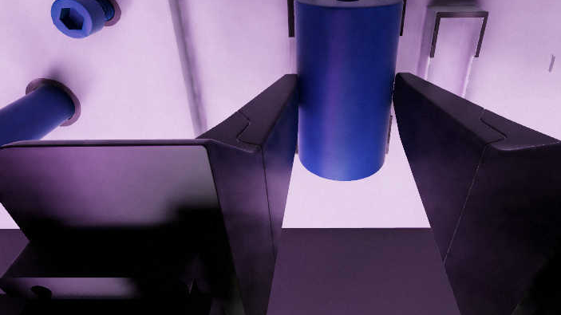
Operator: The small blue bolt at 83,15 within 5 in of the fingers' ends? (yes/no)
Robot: Yes.
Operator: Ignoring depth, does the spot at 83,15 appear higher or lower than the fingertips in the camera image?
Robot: Higher.
